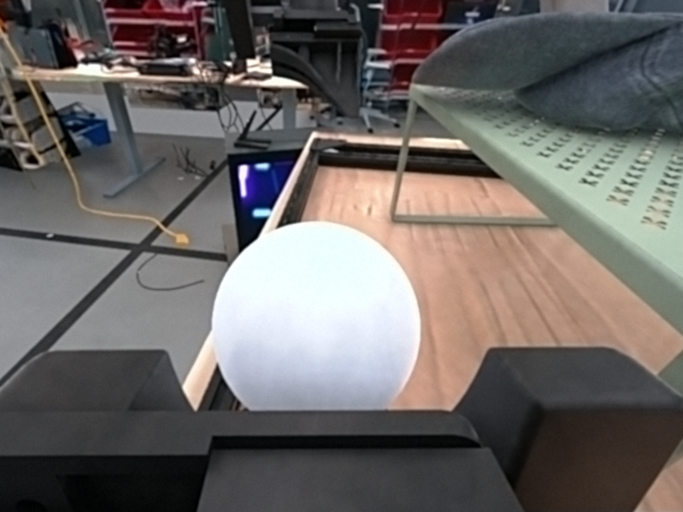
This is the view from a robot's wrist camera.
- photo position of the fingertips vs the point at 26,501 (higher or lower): Higher.
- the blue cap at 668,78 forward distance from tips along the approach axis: 7.2 centimetres.
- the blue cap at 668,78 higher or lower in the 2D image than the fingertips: Higher.
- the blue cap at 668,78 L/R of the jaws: Right.
